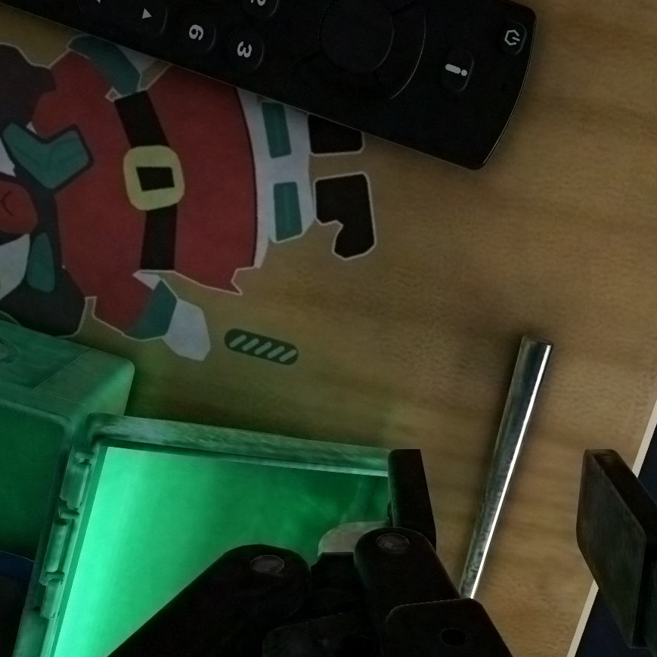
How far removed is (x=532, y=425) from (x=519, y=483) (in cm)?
1.8

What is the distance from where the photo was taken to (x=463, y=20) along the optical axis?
0.19 m

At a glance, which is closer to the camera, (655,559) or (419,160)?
(655,559)

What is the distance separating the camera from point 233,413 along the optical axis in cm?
22.5

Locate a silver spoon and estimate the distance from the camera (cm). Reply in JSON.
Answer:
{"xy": [533, 345], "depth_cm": 20.8}

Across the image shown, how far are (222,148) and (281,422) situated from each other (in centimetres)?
7.4

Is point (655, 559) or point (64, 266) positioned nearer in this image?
point (655, 559)

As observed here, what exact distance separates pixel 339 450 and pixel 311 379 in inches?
1.19

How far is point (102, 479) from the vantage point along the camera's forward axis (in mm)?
201

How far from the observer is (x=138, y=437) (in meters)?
0.17

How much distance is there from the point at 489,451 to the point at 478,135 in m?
0.09

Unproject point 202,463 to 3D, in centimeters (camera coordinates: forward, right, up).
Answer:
(21.9, -3.4, -3.6)

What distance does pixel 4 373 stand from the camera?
0.604ft

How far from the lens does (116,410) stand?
0.21 m

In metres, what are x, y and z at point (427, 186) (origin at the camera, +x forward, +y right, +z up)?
(0.208, 0.025, 0.036)

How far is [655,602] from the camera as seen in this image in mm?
123

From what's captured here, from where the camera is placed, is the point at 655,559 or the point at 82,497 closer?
the point at 655,559

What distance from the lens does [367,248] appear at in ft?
0.70
